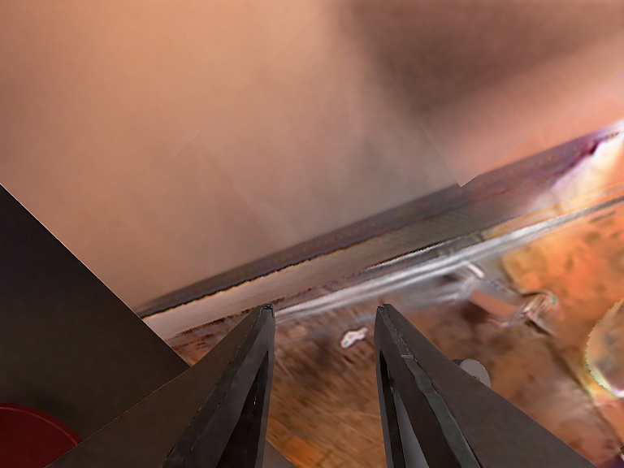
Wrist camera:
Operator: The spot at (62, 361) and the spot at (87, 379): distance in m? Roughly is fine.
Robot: 0.11
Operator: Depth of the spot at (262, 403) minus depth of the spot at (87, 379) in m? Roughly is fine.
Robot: -1.07
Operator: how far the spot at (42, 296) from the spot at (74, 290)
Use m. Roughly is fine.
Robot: 0.12
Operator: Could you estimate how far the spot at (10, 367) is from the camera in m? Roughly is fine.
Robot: 1.15
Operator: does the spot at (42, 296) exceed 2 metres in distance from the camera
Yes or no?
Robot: No.
